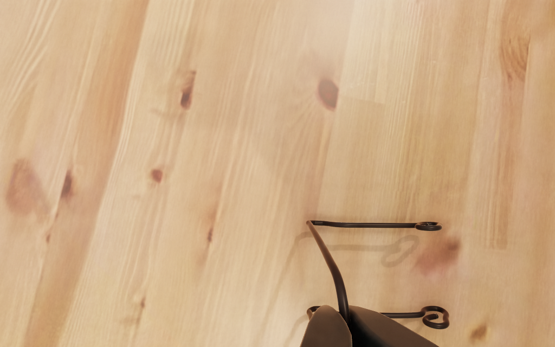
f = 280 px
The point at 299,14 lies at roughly 28.2 cm from the camera.
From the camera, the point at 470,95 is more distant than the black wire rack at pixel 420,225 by 6.1 cm.
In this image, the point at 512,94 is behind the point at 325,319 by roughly 17.7 cm.
